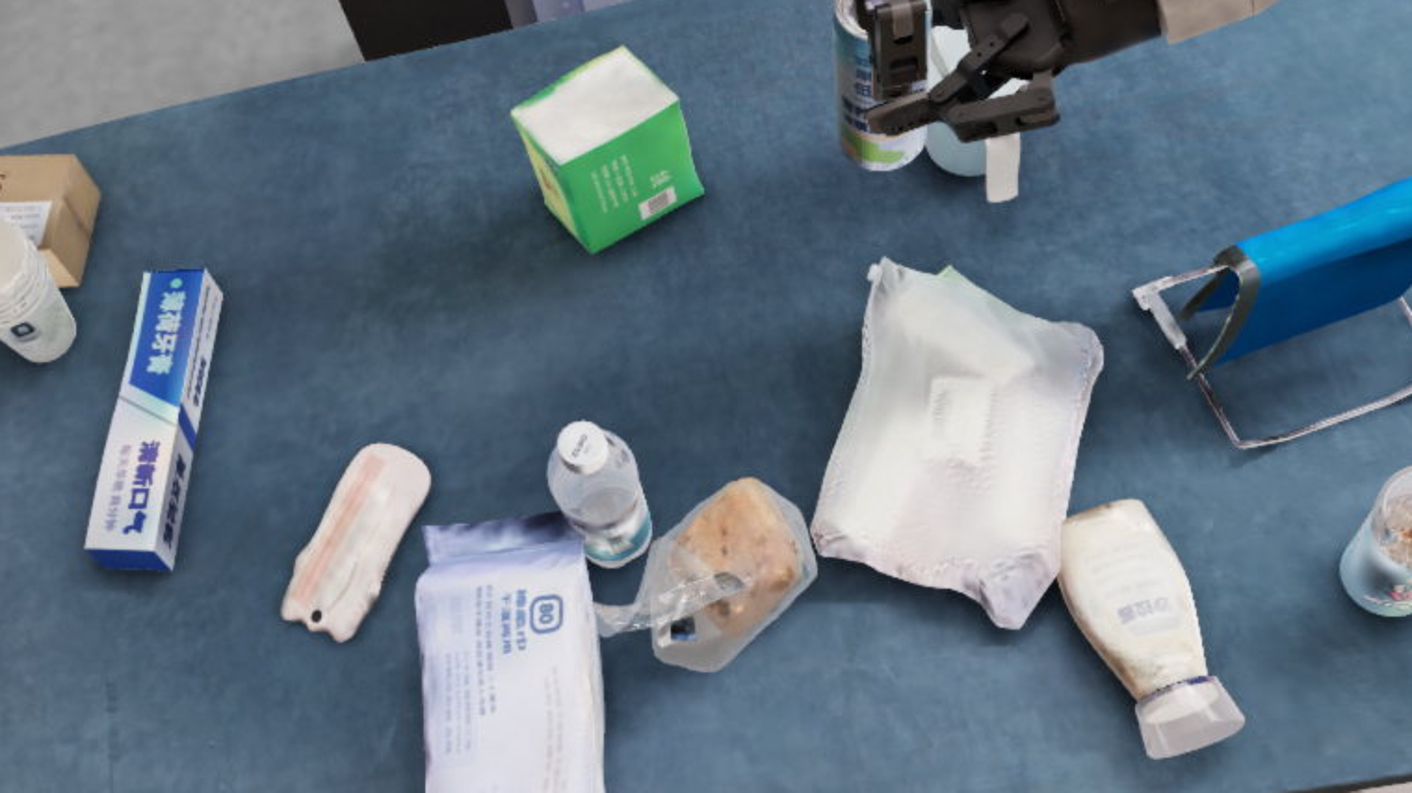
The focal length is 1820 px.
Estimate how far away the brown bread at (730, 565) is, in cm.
122.3
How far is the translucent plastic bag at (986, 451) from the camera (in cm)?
117.4
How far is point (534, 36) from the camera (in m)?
1.477
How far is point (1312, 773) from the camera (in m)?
1.119
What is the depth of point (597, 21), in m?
1.472
